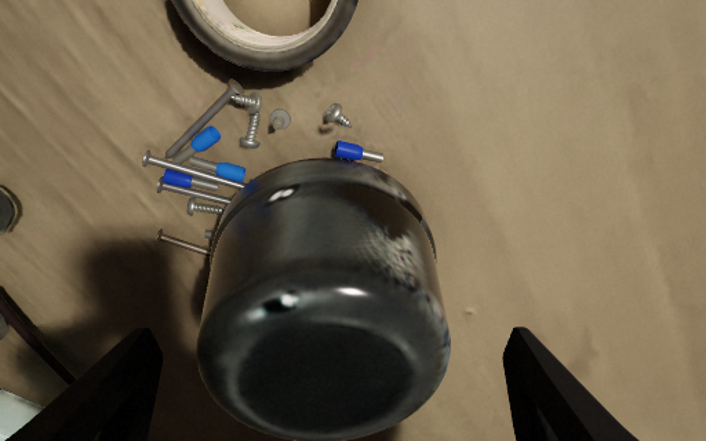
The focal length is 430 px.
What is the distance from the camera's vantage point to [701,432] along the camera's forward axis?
7.90 inches

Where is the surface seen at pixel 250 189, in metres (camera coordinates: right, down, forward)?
(-0.030, -0.009, 0.126)

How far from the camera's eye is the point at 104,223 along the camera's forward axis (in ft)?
0.48

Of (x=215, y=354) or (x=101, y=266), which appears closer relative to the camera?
(x=215, y=354)

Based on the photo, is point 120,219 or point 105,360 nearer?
point 105,360

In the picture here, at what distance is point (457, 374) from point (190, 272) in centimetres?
11.7

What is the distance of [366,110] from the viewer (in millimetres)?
129

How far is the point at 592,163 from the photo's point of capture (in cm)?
13.7

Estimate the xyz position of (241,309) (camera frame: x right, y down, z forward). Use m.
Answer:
(-0.024, 0.019, 0.094)

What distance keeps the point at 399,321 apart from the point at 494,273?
7.5 centimetres

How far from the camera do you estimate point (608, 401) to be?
19.3 centimetres

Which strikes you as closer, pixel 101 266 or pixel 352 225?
pixel 352 225

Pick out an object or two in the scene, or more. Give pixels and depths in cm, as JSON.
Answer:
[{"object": "black tape roll", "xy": [217, 18], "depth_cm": 10.2}, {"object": "nail", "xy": [167, 237], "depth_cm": 14.6}, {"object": "screw", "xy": [217, 210], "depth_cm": 14.1}, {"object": "dark wire", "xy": [66, 376], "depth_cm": 17.3}, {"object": "blue ferrule", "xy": [196, 161], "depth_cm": 13.3}, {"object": "black cylindrical container", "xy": [301, 254], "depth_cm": 9.6}]

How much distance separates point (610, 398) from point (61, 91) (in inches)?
9.48

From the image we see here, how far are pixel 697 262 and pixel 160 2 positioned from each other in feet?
0.63

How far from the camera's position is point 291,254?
9.7cm

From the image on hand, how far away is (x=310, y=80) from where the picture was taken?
0.12 meters

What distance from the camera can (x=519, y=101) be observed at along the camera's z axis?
0.418 feet
